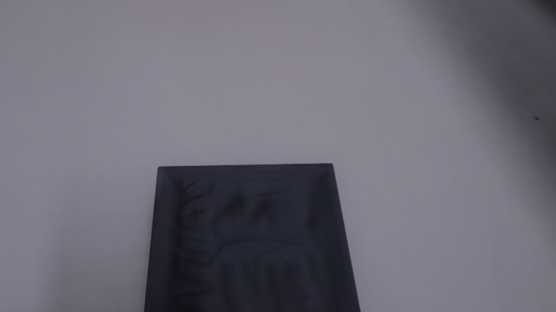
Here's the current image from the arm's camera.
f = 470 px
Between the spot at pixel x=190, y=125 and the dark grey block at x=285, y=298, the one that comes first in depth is the dark grey block at x=285, y=298.
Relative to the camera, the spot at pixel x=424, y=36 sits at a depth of 26.7 cm.
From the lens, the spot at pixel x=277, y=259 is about 12.6 cm away.
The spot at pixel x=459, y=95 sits 24.2 cm from the camera.
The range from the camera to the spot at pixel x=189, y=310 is 11.7 cm.
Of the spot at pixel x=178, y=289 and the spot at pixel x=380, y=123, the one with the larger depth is the spot at pixel x=380, y=123.
